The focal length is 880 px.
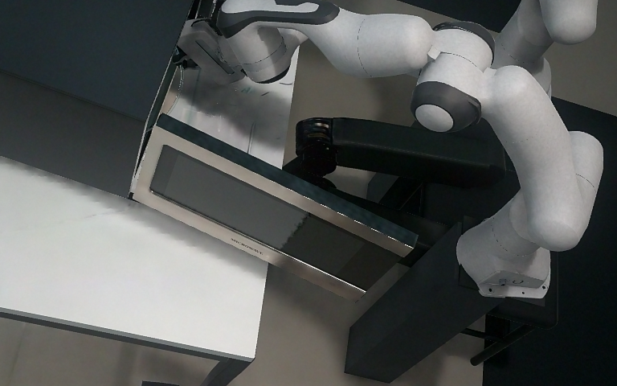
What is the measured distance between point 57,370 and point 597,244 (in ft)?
5.934

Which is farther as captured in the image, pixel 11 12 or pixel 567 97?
pixel 567 97

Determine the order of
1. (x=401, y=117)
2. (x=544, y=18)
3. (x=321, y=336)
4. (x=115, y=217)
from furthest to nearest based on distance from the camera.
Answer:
(x=401, y=117) > (x=321, y=336) > (x=544, y=18) > (x=115, y=217)

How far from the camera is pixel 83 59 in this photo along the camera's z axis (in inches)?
59.12

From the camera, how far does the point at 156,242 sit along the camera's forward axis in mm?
1740

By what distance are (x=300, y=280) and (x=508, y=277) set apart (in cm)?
88.8

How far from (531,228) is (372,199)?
3.829ft

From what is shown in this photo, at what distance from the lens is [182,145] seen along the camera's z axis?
4.943 feet

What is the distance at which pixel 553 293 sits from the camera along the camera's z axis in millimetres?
2325

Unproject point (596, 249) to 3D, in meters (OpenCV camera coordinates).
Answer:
(0.979, 0.193, 2.997)

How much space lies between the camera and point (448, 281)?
1927 millimetres

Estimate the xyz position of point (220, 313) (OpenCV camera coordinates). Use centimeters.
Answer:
(-17.1, 23.3, 171.2)

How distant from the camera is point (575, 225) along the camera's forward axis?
5.158 feet

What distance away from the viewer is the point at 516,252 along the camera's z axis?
5.863ft

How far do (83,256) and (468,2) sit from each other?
2139mm

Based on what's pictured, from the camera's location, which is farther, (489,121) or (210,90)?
(210,90)

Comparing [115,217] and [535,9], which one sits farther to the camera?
[535,9]

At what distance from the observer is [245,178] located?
152.5cm

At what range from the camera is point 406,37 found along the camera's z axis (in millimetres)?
1478

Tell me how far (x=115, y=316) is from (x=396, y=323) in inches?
31.64

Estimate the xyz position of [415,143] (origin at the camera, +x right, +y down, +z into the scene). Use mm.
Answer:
(276, -127, 2269)

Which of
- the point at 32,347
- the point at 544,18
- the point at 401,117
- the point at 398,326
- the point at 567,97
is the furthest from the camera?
the point at 567,97

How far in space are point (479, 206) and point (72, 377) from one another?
1174mm
